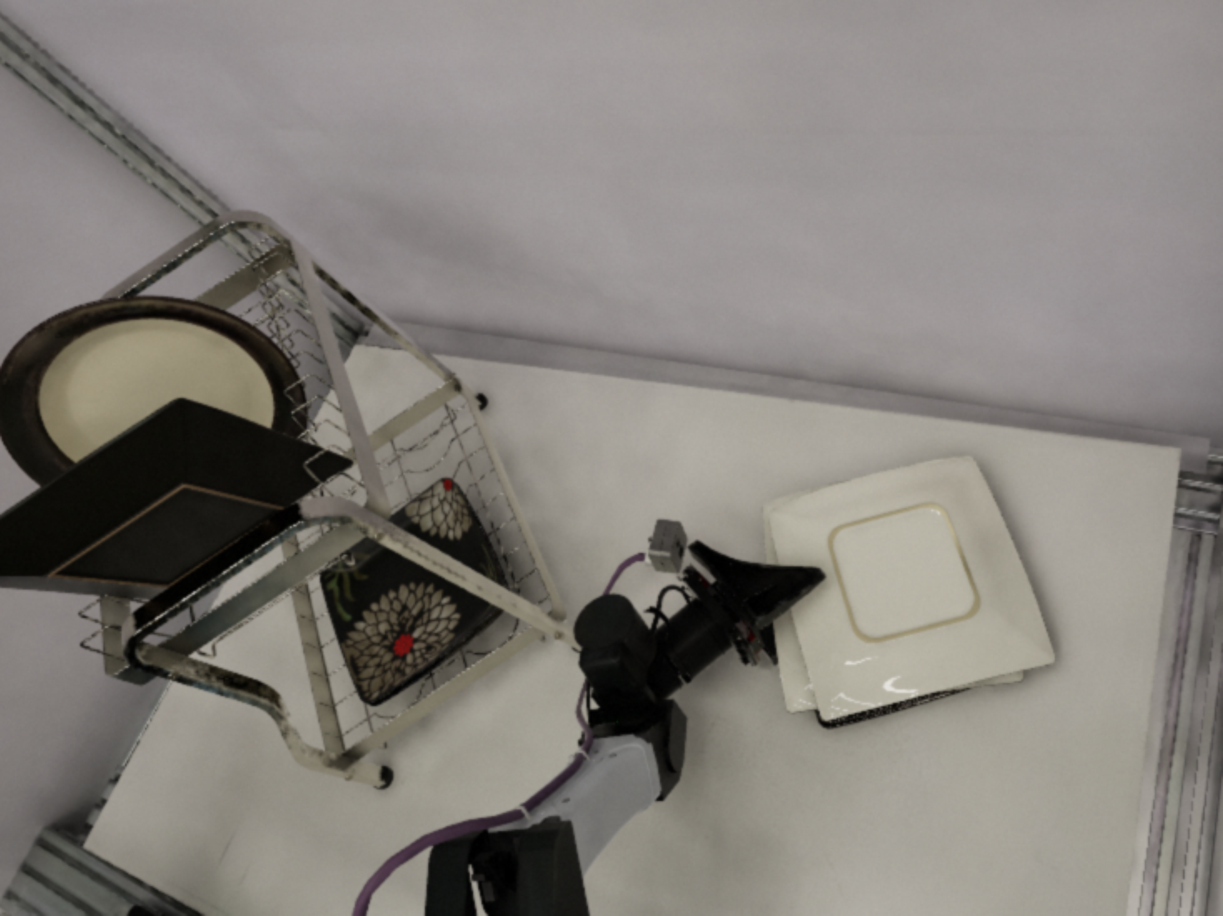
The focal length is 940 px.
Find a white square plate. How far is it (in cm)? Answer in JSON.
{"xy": [878, 537], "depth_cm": 88.9}
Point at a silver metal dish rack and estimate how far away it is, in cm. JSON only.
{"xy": [117, 635], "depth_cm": 76.4}
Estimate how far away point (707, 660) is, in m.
0.855
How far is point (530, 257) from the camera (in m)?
1.051
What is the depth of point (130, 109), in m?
1.065
